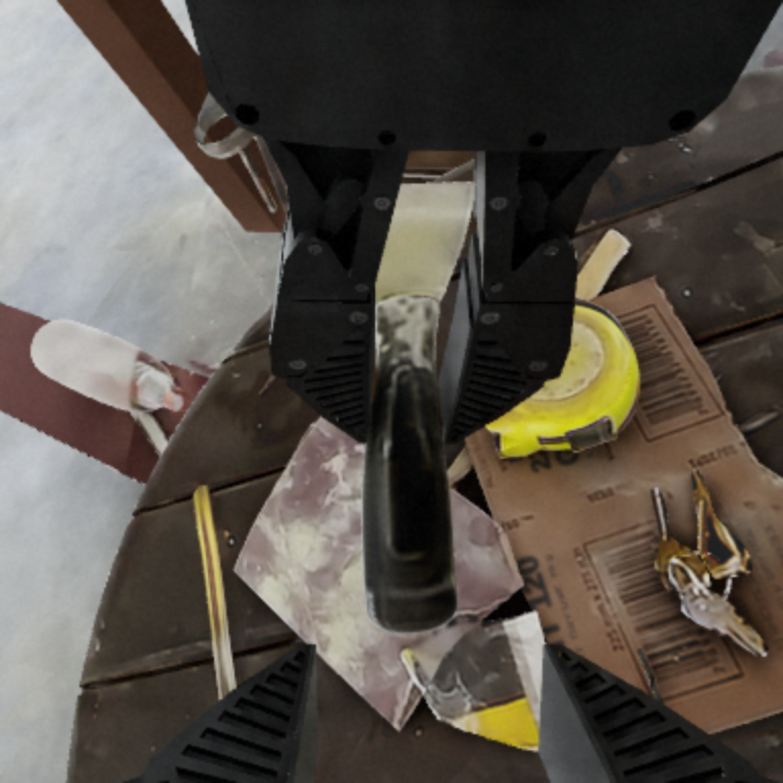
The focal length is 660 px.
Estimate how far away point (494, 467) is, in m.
0.360
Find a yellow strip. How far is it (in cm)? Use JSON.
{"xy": [223, 677], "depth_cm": 37.7}
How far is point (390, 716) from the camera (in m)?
0.329
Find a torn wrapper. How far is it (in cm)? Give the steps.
Pixel: (492, 682)
Opposite edges: (480, 735), (488, 620)
Size in pixels = √((488 - 480)² + (735 - 620)²) = 115 px
Physical size ≈ 5.2 cm
Depth = focal length × physical size / size in pixels = 660 × 5.2 / 115 = 29.8 cm
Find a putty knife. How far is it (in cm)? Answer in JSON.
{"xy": [396, 488], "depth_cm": 20.3}
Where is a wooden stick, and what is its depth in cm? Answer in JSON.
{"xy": [592, 278], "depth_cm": 39.8}
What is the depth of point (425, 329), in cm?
23.4
